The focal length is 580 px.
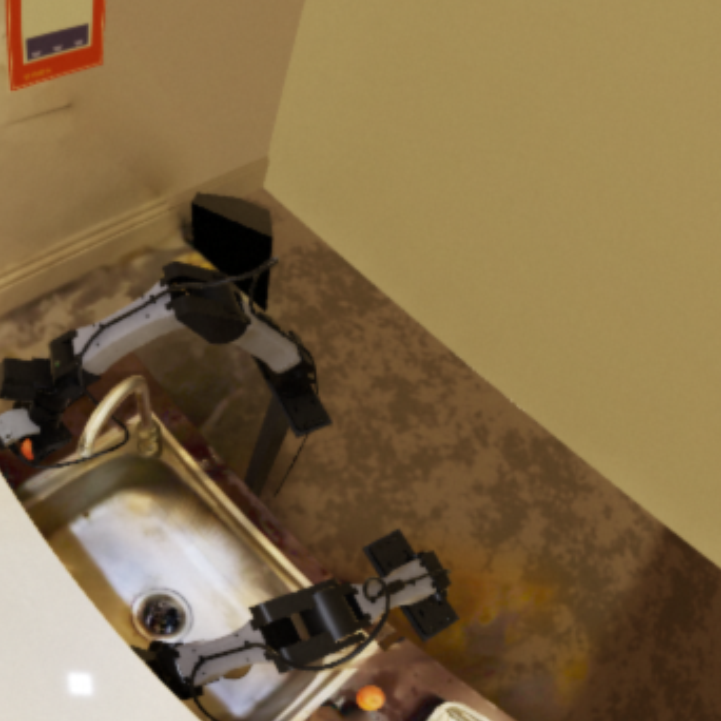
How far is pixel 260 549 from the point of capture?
993mm

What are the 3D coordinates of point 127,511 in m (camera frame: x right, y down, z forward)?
(-0.466, 0.331, 1.116)

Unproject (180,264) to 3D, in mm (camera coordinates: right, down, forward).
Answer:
(-255, -128, 788)

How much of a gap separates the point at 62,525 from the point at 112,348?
490 millimetres

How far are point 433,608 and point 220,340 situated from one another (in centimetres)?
60.8

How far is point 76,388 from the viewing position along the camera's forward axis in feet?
2.628

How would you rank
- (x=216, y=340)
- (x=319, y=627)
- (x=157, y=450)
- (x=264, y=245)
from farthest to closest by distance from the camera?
1. (x=264, y=245)
2. (x=157, y=450)
3. (x=216, y=340)
4. (x=319, y=627)

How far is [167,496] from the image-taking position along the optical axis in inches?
43.65

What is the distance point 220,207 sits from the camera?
2170 mm

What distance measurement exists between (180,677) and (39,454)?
0.425 meters

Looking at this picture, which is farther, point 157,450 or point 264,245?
point 264,245

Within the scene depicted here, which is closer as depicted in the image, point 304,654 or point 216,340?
point 304,654

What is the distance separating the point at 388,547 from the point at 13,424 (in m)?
0.675

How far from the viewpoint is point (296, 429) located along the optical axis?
113.9 centimetres

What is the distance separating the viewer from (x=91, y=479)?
3.280 feet

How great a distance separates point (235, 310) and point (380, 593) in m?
0.445

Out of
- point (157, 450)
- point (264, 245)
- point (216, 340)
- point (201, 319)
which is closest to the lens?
point (201, 319)

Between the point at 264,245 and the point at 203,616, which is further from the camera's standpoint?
the point at 264,245

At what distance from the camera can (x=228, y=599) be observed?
108.5 centimetres

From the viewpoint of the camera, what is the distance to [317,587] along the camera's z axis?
0.695 meters

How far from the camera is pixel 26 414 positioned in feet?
2.846

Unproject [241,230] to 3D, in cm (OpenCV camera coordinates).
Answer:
(-43.6, -46.3, 204.8)

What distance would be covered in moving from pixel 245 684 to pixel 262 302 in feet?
4.031
